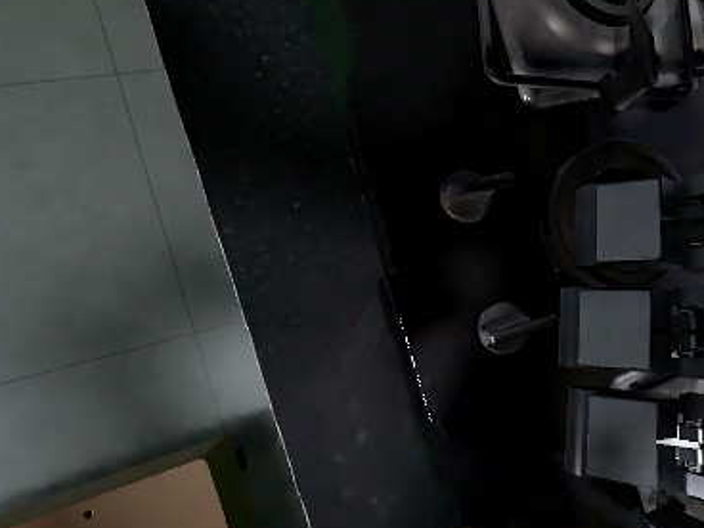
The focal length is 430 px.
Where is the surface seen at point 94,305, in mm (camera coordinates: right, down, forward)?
(-492, 103, 1104)

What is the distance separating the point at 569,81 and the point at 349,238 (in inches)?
7.63

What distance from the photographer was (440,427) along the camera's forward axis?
26.4 cm

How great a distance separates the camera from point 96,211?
44.62 inches

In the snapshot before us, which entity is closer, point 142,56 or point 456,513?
point 456,513

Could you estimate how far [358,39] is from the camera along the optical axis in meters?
0.302

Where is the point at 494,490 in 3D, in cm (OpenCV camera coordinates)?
(10.1, 15.4, 25.8)

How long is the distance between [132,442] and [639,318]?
3.741ft

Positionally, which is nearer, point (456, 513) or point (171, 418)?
point (456, 513)

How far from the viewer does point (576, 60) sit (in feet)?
0.986

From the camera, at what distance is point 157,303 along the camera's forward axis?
110.4 cm

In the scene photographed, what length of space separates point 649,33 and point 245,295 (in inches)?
11.77

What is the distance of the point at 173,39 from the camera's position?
12.22 inches

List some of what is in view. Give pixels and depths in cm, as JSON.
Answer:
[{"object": "stove knob", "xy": [465, 196], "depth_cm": 26.0}]

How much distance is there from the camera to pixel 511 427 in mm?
263

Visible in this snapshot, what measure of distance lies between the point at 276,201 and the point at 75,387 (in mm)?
973

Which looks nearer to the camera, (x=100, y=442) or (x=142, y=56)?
(x=100, y=442)

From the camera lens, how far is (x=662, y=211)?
117 mm
